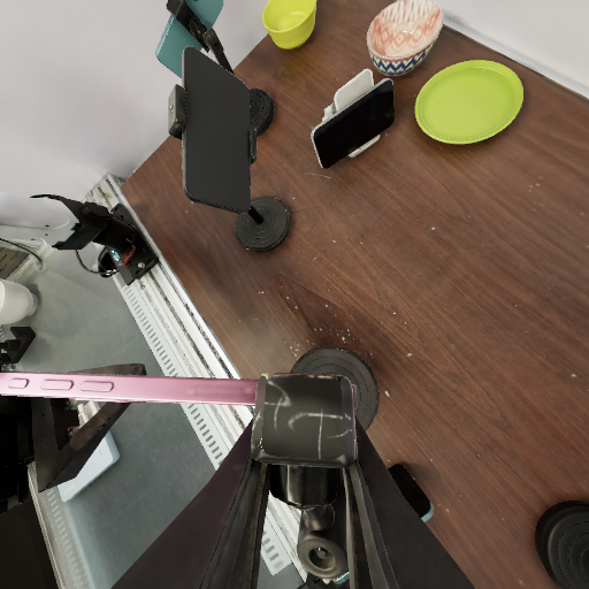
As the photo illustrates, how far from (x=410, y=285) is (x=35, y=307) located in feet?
2.863

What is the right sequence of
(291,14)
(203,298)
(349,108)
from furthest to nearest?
(291,14) → (203,298) → (349,108)

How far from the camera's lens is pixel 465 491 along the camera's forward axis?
319 millimetres

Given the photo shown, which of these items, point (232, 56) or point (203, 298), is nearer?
point (203, 298)

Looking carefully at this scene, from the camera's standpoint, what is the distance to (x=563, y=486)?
0.967 ft

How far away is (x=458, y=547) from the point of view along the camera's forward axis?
0.312m

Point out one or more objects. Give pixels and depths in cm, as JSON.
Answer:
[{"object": "pink phone", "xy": [207, 394], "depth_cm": 7.3}, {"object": "black round base stand", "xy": [310, 425], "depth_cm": 6.0}, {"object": "black phone", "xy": [219, 125], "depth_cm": 24.0}, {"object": "green plate", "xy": [453, 96], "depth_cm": 40.0}]

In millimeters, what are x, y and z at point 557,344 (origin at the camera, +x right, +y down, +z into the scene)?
(356, 68, 318)

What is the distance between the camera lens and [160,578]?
0.038 meters

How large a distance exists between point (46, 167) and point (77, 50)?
0.816 feet

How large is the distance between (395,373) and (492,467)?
164 millimetres

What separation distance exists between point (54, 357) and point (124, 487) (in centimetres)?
34.3

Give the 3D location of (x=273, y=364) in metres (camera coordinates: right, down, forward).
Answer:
(-0.038, 0.124, 0.417)

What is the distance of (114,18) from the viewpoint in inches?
17.22

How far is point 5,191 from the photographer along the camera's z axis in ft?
1.704

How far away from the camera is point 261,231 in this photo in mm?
440

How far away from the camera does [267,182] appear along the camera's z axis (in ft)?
1.573

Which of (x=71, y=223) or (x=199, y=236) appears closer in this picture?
(x=71, y=223)
